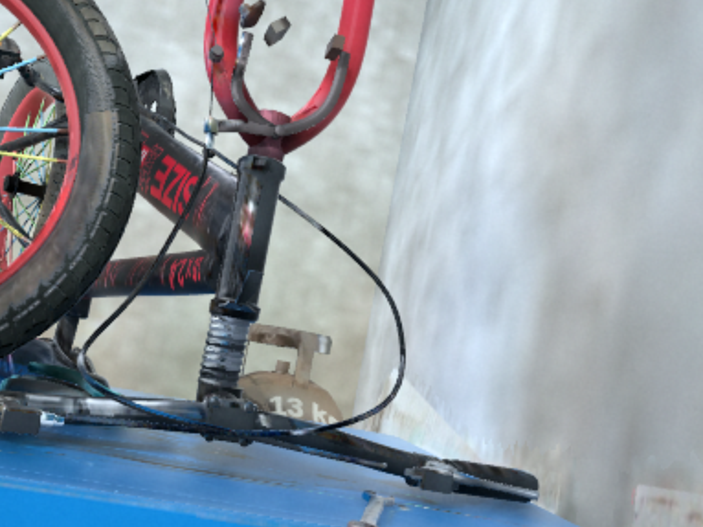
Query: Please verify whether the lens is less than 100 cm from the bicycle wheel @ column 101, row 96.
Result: Yep.
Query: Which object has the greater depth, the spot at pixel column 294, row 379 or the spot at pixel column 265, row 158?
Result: spot at pixel column 294, row 379
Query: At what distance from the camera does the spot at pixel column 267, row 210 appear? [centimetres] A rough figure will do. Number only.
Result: 67
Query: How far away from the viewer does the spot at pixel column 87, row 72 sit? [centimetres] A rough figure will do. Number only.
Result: 66
